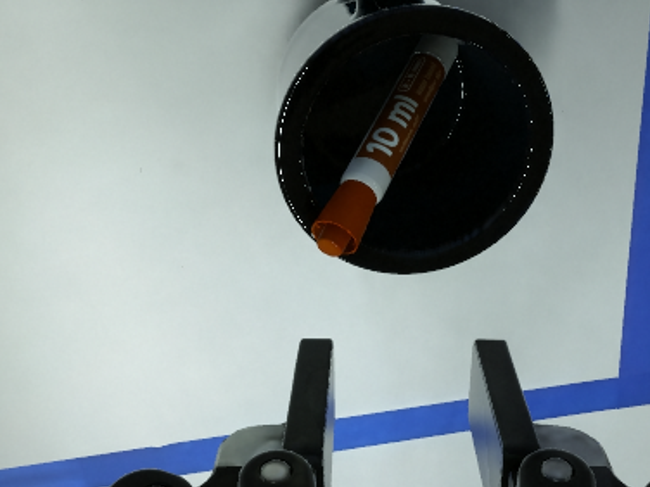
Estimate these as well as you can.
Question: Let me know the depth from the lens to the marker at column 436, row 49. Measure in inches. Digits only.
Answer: 12.9

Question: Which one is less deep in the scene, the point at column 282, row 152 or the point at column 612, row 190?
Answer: point at column 282, row 152

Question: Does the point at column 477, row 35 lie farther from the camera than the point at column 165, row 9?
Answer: no

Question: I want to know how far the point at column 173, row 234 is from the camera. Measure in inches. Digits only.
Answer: 15.2

